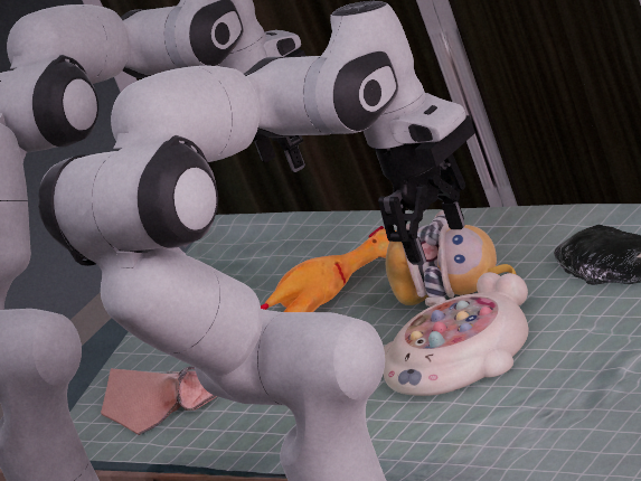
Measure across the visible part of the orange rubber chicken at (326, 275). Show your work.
Real size ~ 6.5 cm
Endpoints: (315, 257), (338, 292)
Size in the image = sqrt((338 - 315)**2 + (292 - 257)**2) = 42 px
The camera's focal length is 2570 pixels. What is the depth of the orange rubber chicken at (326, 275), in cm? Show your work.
Depth = focal length * real size / size in the image = 2570 * 6.5 / 42 = 397.7 cm
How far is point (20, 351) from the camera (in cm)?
325.4
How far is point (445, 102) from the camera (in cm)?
319.1
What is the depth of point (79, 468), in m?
3.39
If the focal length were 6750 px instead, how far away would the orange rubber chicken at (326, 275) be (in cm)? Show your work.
Depth = focal length * real size / size in the image = 6750 * 6.5 / 42 = 1044.6 cm
